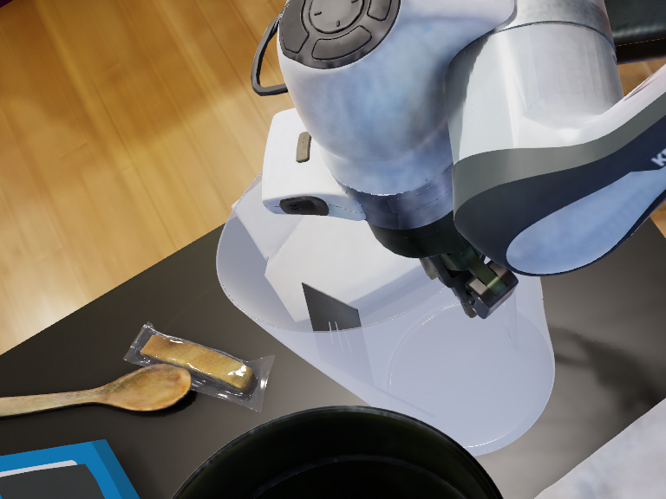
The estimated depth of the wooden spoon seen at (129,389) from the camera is 1.52 meters.
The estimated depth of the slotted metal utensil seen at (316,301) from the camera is 1.20 meters.
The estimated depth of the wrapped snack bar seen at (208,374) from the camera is 1.48 meters.
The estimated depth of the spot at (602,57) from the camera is 0.82 meters.
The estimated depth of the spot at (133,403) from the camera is 1.51 meters.
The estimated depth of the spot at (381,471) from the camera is 1.18 meters.
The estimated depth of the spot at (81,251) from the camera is 2.60 meters.
